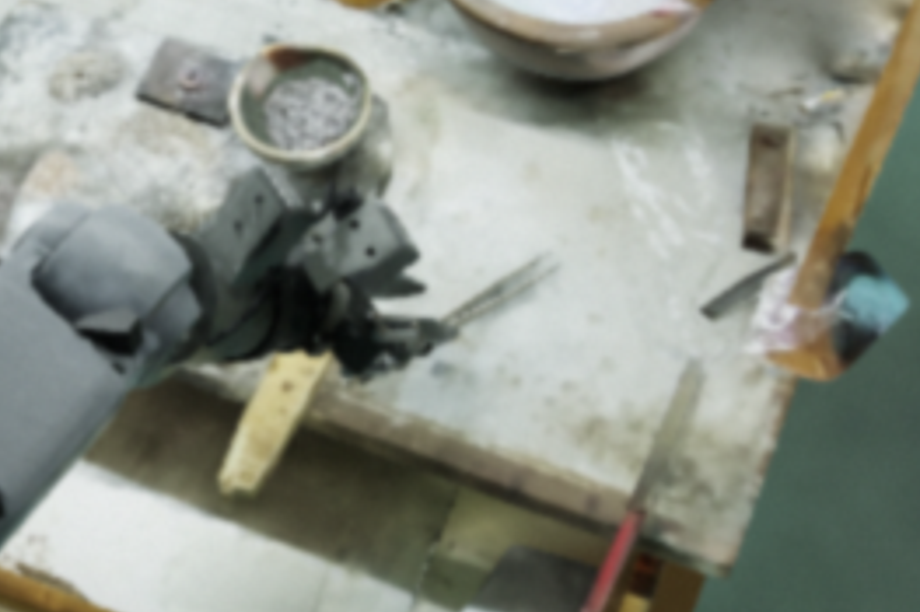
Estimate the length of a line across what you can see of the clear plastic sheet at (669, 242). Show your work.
Physical size: about 7.7 cm
Endpoints: (612, 251), (724, 235)
Apparent size = sqrt((724 - 612)^2 + (251 - 235)^2) = 113 px
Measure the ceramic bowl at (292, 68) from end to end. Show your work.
Physical size: about 9.7 cm
Endpoints: (228, 106), (369, 106)
Apparent size = 369 - 228 = 141 px
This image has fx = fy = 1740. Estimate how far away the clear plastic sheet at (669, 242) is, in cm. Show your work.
Depth = focal length * physical size / apparent size = 1740 * 7.7 / 113 = 118.6 cm
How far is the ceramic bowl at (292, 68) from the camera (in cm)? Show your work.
Depth = focal length * physical size / apparent size = 1740 * 9.7 / 141 = 119.7 cm
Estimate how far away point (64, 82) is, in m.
1.247
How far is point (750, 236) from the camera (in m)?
1.180
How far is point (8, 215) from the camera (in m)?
1.187
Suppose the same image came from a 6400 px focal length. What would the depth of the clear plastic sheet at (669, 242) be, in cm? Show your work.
Depth = focal length * physical size / apparent size = 6400 * 7.7 / 113 = 436.1 cm
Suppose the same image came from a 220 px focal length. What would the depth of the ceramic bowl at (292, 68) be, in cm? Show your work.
Depth = focal length * physical size / apparent size = 220 * 9.7 / 141 = 15.1 cm
